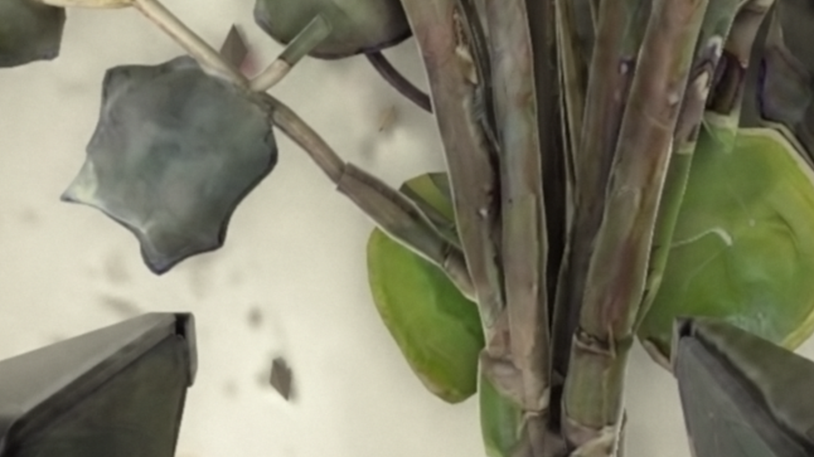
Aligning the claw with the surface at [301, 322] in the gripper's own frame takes 18mm to the left and 20mm down.
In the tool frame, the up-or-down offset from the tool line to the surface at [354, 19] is 23mm up.
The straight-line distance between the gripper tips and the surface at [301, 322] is 40mm.
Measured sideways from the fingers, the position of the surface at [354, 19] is 8mm to the left.
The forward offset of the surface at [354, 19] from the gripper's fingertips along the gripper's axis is 10mm.
